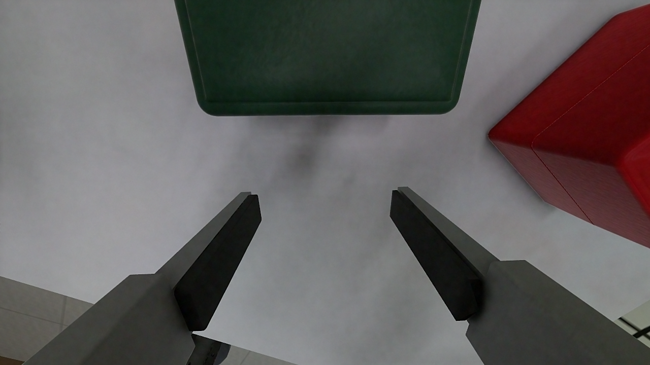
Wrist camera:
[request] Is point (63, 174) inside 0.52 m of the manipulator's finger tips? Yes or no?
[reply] yes
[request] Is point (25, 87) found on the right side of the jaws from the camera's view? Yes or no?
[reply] no
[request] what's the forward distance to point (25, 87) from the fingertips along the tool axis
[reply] I'd say 87 mm.
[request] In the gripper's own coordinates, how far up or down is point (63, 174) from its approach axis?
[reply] It's 15 mm down.
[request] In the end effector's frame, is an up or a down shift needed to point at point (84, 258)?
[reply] Move the gripper down.
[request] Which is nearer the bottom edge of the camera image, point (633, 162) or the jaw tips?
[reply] The jaw tips are nearer the bottom of the camera image than point (633, 162).
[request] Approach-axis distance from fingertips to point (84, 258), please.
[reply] That'd be 88 mm.
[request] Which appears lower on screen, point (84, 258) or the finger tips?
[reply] In the picture, point (84, 258) appears lower than the finger tips.
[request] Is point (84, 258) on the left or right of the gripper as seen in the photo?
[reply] Left, no doubt.
